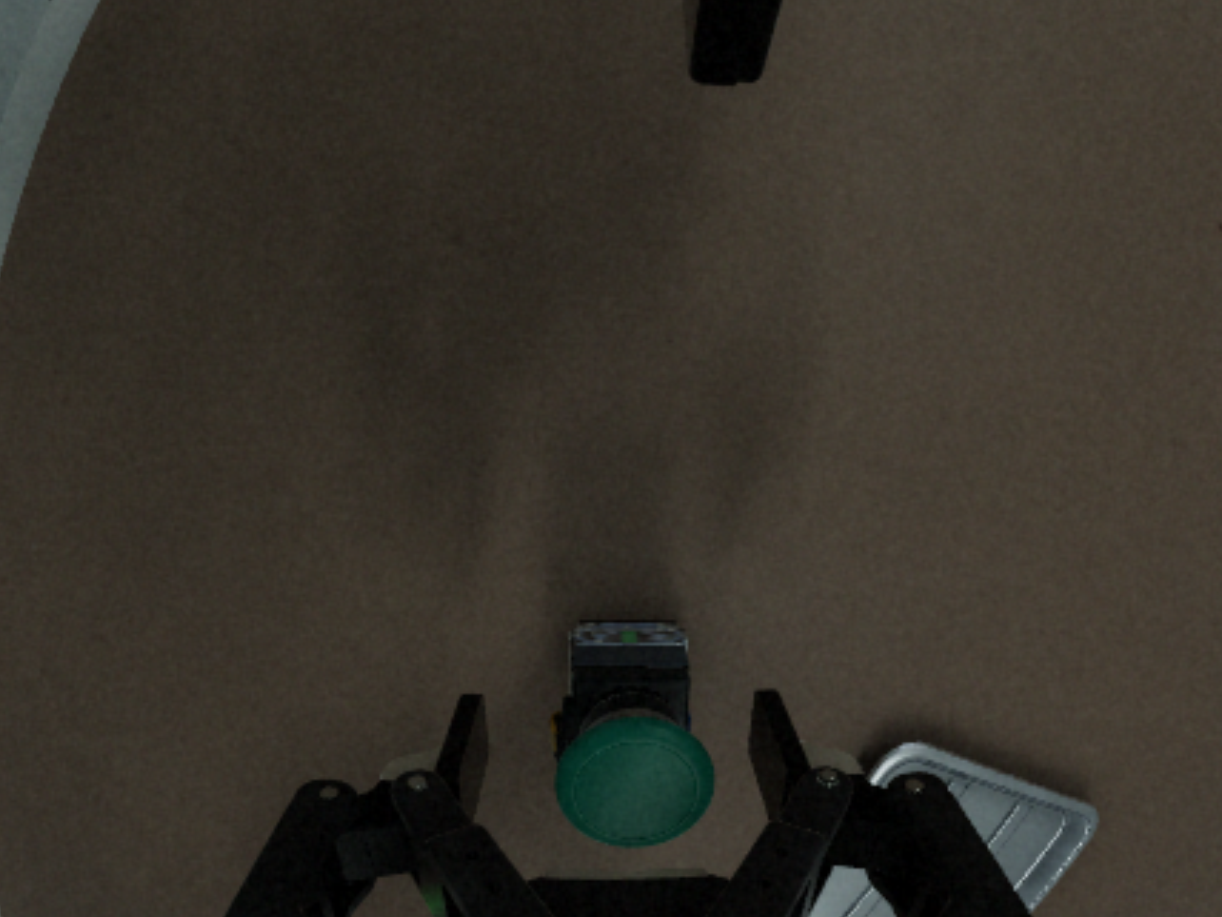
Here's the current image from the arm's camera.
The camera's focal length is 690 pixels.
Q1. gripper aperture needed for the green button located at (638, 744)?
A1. roughly 40 mm

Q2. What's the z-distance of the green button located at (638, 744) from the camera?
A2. roughly 156 mm

